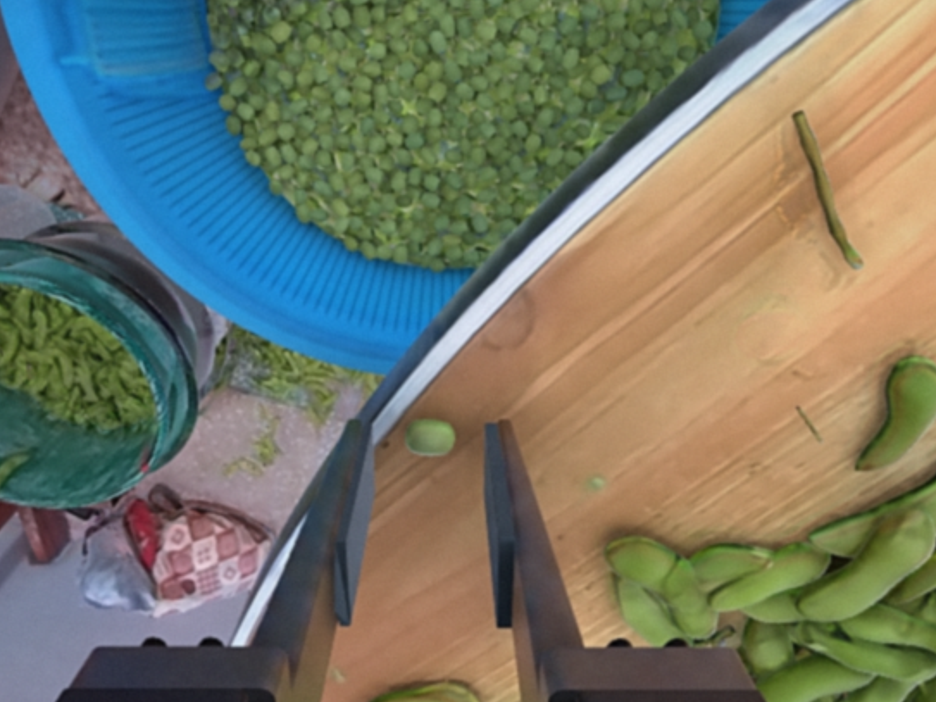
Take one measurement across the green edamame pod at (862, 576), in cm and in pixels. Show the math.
Real size ≈ 4.6 cm
Edge pixels: (811, 620), (930, 518)
Size in pixels = √((930 - 811)² + (620 - 518)²) = 157 px
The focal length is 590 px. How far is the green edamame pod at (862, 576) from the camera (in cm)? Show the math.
Distance from the camera = focal length × real size / size in pixels = 590 × 4.6 / 157 = 17.3 cm
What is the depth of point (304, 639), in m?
0.091
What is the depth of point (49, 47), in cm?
29.7
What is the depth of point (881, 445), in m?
0.161
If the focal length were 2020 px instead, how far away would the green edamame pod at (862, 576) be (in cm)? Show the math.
Distance from the camera = focal length × real size / size in pixels = 2020 × 4.6 / 157 = 59.2 cm
